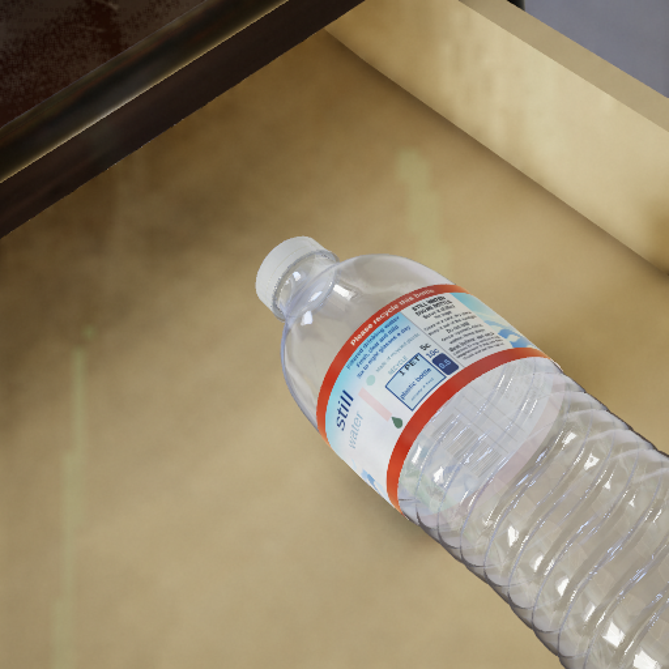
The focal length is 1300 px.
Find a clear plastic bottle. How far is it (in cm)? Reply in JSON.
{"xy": [535, 471], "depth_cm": 34.4}
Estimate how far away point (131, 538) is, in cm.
42.7
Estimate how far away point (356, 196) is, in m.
0.504
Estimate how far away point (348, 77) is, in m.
0.546
